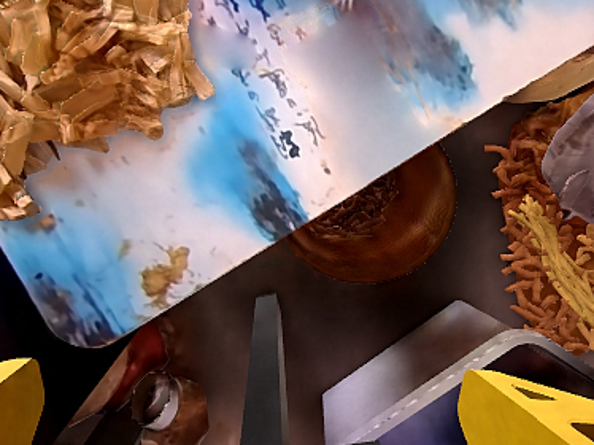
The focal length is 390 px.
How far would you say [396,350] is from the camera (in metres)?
0.845

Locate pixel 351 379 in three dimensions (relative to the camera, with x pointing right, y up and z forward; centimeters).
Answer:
(7.9, -29.8, 85.7)

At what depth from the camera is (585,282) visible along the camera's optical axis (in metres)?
0.872

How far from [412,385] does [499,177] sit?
0.415 m

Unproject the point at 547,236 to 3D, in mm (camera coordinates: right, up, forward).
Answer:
(433, -9, 852)

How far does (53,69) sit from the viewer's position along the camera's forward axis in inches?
9.74

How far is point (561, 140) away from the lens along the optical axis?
1.183 ft

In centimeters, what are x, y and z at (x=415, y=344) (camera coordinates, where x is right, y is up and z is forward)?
(19.1, -21.3, 82.2)

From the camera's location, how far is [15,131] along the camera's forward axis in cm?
26.1

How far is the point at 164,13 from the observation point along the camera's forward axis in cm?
28.2

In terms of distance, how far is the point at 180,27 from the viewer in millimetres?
282

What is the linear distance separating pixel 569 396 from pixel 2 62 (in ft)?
1.191

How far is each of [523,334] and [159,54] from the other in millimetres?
624

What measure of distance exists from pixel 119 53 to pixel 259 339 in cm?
47.8

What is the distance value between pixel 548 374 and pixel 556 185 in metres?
0.519

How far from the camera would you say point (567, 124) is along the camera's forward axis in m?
0.364

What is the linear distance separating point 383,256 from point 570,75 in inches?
15.44

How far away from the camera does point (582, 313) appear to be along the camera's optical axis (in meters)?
0.879
